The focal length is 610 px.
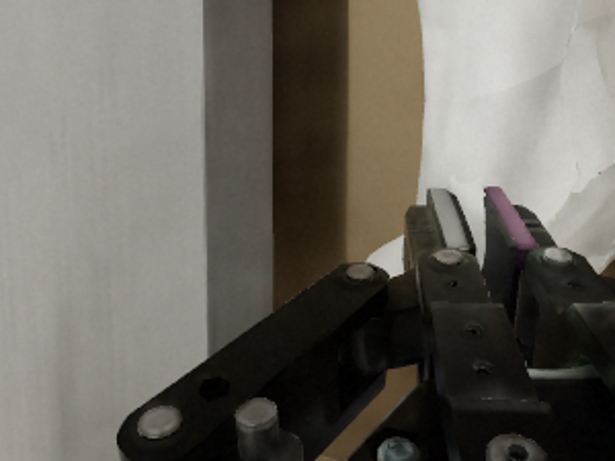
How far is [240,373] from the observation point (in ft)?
0.31

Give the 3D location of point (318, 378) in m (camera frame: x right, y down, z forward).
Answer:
(0.002, 0.025, 0.106)

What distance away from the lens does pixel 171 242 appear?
194 mm

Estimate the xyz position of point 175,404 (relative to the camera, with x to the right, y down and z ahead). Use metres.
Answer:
(-0.019, 0.024, 0.089)

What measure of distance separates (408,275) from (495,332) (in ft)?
0.12

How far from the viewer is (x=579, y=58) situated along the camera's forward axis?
19.6cm

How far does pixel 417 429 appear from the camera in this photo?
8.5 cm

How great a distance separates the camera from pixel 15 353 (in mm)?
238

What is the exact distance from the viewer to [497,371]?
8.5 cm

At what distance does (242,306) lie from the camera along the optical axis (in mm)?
209

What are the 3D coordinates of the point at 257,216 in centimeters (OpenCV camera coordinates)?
(-1.7, -0.5, 21.1)

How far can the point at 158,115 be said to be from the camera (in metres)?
0.19

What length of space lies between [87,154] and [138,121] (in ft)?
0.08

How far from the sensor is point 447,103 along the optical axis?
0.488 feet
